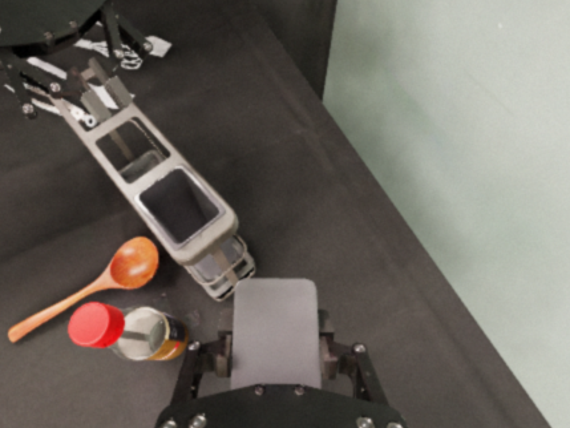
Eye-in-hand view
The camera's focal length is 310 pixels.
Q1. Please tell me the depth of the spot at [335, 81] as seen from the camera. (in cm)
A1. approximately 101.1 cm

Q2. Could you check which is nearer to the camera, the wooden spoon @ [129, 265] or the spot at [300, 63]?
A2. the wooden spoon @ [129, 265]

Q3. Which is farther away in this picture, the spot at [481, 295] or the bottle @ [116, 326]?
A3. the spot at [481, 295]

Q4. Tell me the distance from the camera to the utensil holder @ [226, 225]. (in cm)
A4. approximately 24.1 cm

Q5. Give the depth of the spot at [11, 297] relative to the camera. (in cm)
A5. approximately 36.7 cm

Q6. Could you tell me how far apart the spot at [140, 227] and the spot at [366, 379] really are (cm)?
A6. approximately 36.3 cm

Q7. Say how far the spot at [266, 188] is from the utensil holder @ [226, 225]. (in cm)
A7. approximately 20.3 cm

